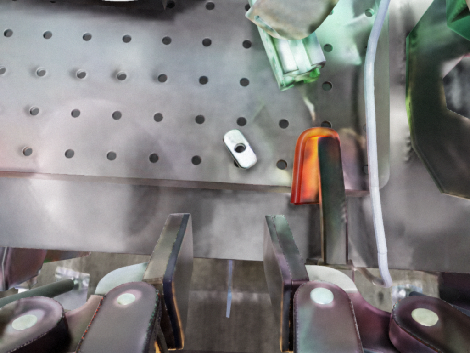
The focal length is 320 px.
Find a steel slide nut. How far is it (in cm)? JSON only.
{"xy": [243, 156], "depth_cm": 18.8}
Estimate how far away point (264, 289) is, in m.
1.002
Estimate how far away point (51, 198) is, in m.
0.204
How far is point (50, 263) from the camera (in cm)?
102.1
